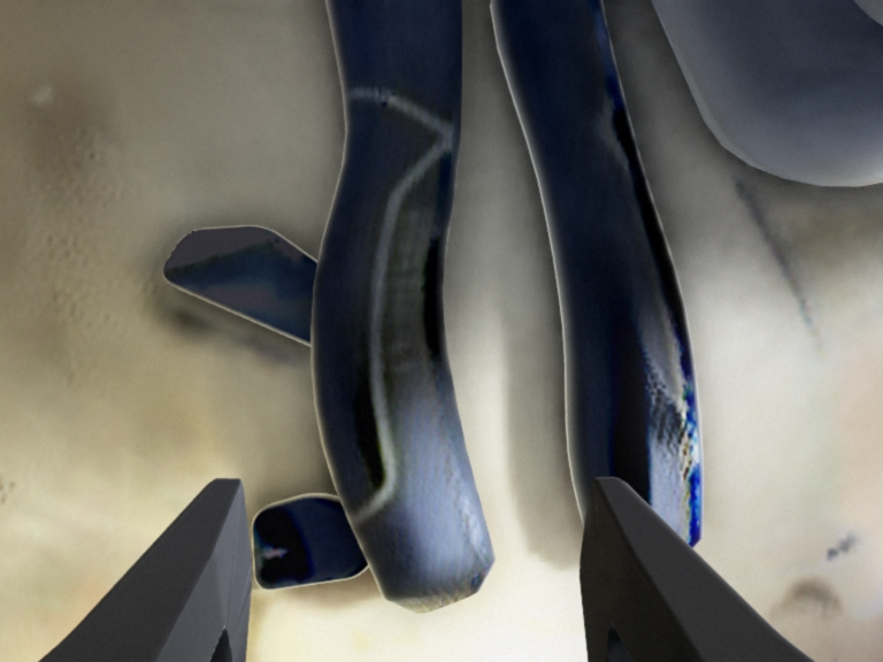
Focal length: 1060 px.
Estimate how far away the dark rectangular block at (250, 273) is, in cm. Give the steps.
Actual span: about 1.6 cm
Edges: (233, 313), (270, 229)
Span in pixels = sqrt((270 - 233)^2 + (313 - 229)^2) = 92 px
Distance = focal length * actual span / span in pixels = 1060 * 1.6 / 92 = 18.4 cm
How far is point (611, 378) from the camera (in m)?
0.17
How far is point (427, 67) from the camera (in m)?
0.17
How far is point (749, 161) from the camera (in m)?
0.19
